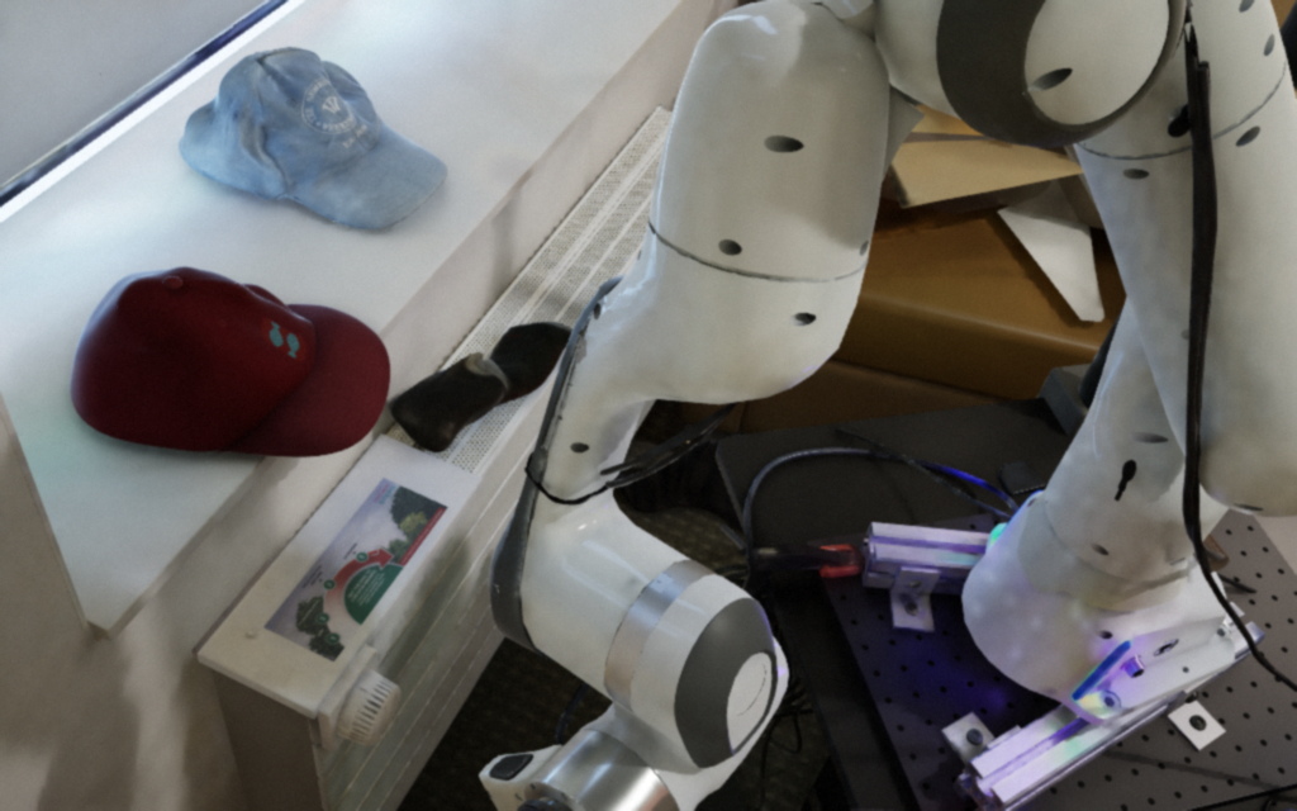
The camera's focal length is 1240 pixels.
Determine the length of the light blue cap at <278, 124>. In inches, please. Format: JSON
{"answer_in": 9.6}
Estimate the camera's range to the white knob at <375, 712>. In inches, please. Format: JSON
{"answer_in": 44.3}
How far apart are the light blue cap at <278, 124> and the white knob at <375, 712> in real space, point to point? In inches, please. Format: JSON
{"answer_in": 23.4}
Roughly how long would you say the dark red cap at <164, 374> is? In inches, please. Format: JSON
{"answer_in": 10.2}
